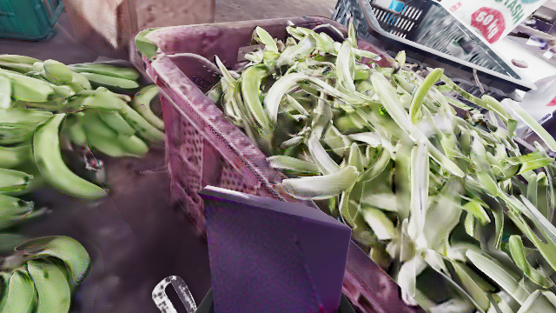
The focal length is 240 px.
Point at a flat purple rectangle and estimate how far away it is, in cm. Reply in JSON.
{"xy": [255, 273], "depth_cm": 8.3}
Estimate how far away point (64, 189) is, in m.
0.362
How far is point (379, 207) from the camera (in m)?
0.187
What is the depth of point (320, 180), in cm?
16.4
